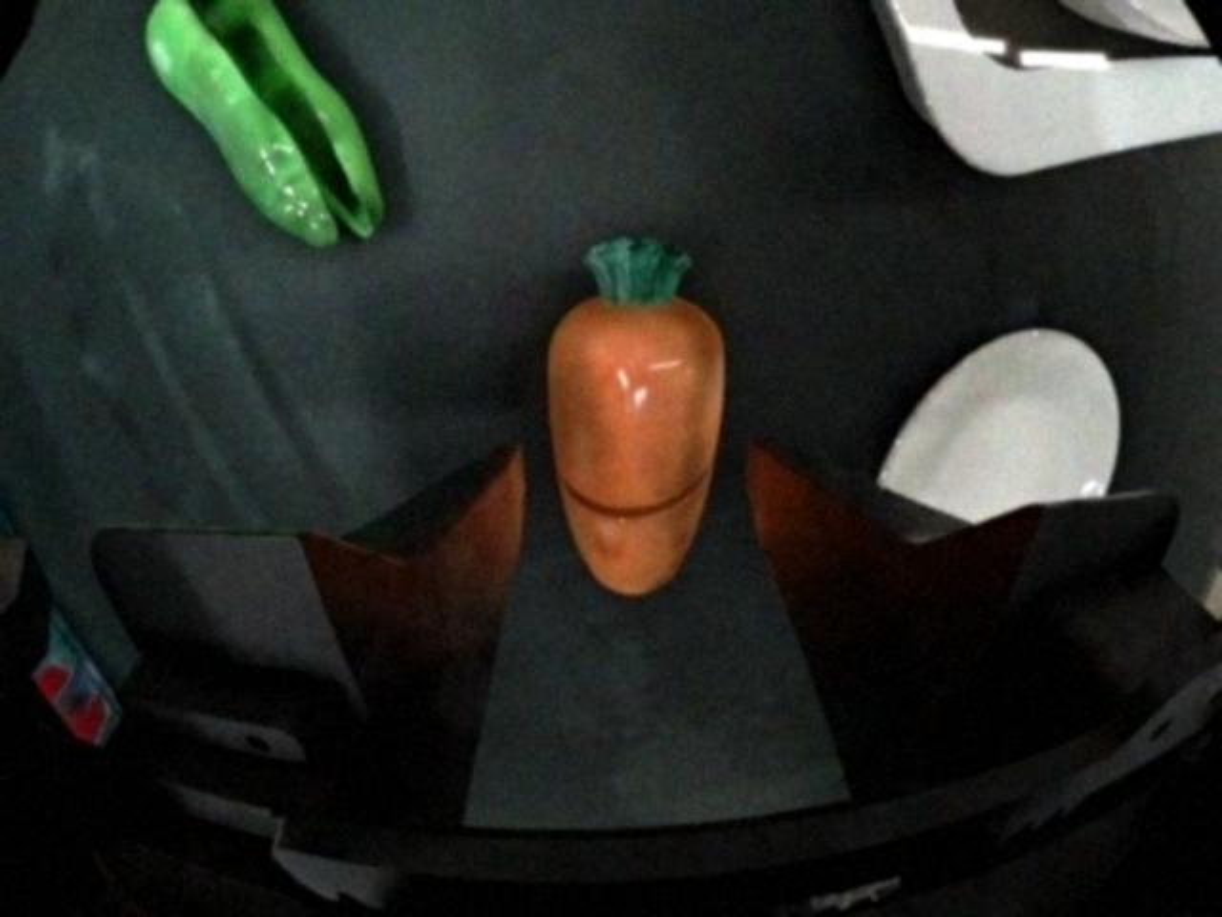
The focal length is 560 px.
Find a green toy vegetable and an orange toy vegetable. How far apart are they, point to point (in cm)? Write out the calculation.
Green toy vegetable: pixel (252, 123), depth ~ 8.2 cm
Orange toy vegetable: pixel (665, 432), depth ~ 9.8 cm
Offset across the image ~ 10.2 cm
Depth offset = 9.8 - 8.2 = 1.6 cm
Distance = sqrt(offset across the image**2 + depth offset**2) = sqrt(10.2**2 + 1.6**2) = 10.3 cm
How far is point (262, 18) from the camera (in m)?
0.071
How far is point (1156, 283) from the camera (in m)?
0.115
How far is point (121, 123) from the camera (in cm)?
8.9
